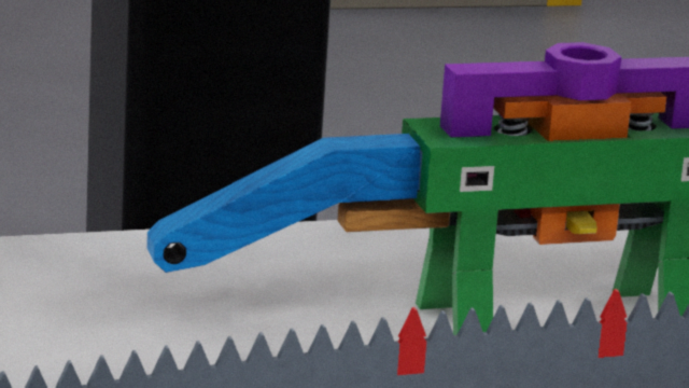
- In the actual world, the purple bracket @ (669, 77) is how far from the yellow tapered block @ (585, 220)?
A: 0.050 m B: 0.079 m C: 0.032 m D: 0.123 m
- B
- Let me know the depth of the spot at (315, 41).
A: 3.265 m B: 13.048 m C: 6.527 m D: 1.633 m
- D
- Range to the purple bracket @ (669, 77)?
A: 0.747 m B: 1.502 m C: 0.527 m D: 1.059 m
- D
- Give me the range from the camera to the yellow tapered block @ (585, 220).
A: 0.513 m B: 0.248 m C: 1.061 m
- C
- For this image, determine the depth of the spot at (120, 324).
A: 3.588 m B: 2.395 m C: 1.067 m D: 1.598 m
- C
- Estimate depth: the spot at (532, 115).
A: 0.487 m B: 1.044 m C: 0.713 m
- B
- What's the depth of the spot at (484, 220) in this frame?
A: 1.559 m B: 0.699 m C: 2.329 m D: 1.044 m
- D
